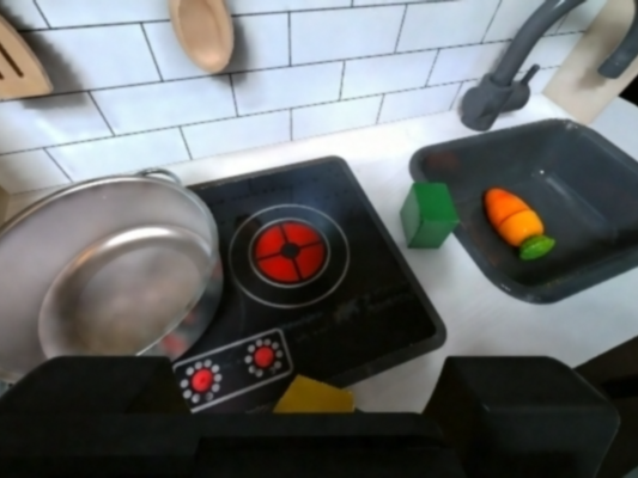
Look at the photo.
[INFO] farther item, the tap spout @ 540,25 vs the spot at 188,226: the tap spout @ 540,25
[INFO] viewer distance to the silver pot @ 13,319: 6.3 inches
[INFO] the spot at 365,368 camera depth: 7.1 inches
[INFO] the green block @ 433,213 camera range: 8.3 inches
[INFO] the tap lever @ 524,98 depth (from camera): 12.4 inches
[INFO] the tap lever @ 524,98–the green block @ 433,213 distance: 8.5 inches
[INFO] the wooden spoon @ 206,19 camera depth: 7.1 inches
